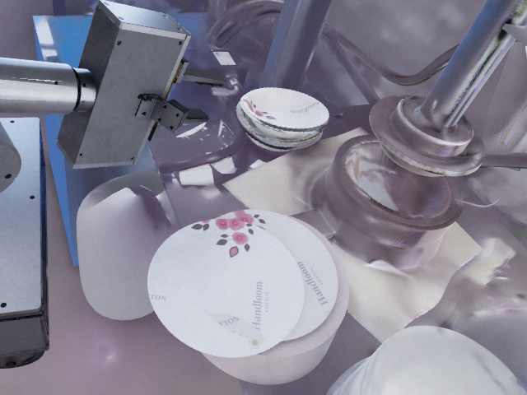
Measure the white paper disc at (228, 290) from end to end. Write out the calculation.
Physical size ≈ 19.3 cm
Edge pixels: (172, 234), (279, 341)
Apparent size = √((279 − 172)² + (341 − 234)²) = 151 px
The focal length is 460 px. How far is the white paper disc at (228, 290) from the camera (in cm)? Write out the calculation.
Depth = focal length × physical size ÷ apparent size = 460 × 19.3 ÷ 151 = 58.8 cm
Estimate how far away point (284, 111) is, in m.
0.927
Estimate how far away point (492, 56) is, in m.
0.531
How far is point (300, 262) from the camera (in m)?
0.609
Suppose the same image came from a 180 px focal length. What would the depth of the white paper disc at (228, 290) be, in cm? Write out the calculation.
Depth = focal length × physical size ÷ apparent size = 180 × 19.3 ÷ 151 = 23.0 cm
